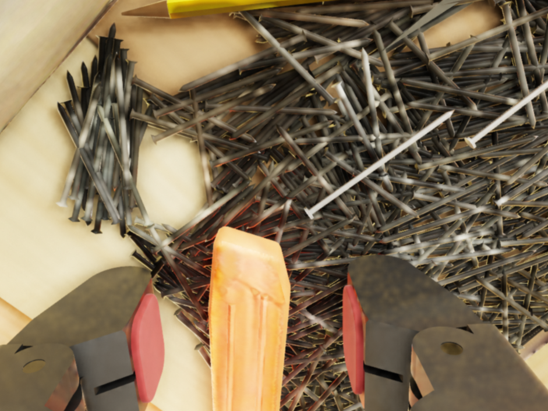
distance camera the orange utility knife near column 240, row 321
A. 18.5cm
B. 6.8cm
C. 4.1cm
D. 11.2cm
A
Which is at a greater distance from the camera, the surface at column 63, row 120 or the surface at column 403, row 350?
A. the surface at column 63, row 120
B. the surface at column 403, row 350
A
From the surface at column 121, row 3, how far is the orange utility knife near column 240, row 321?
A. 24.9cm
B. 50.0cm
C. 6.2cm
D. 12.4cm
D
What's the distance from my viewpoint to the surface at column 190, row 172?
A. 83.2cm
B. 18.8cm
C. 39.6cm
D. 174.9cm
B
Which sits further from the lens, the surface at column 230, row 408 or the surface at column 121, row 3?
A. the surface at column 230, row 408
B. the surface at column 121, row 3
A
